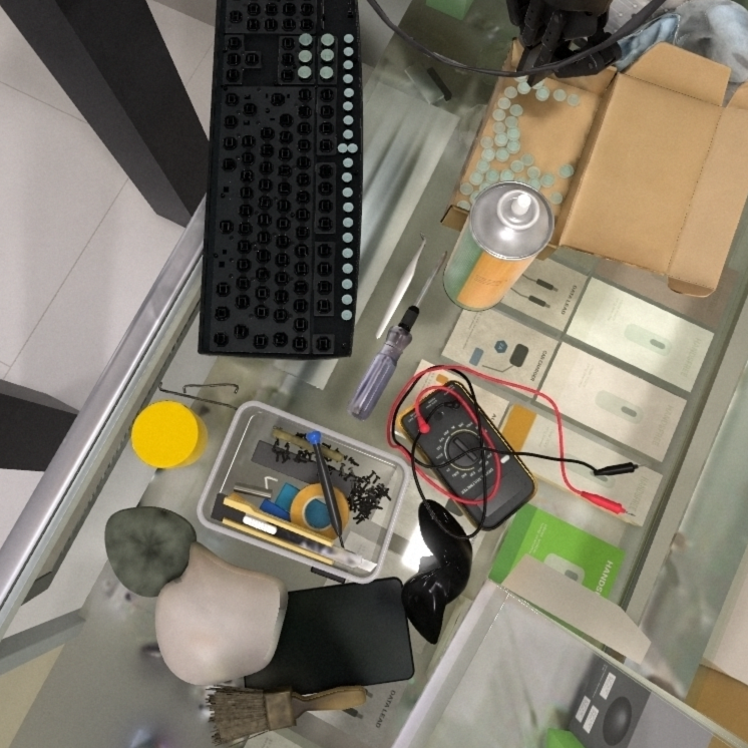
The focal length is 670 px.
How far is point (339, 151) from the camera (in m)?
0.676
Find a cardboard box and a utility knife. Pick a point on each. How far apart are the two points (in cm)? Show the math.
Cardboard box: at (653, 190), depth ≈ 63.3 cm
Utility knife: at (232, 515), depth ≈ 59.6 cm
Offset in the image plane ≈ 49.3 cm
Depth offset = 63.3 - 59.6 = 3.7 cm
Distance = sqrt(offset in the image plane^2 + depth offset^2) = sqrt(49.3^2 + 3.7^2) = 49.4 cm
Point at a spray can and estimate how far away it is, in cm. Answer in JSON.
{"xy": [512, 214], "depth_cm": 48.7}
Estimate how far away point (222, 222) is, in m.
0.662
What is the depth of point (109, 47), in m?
0.951
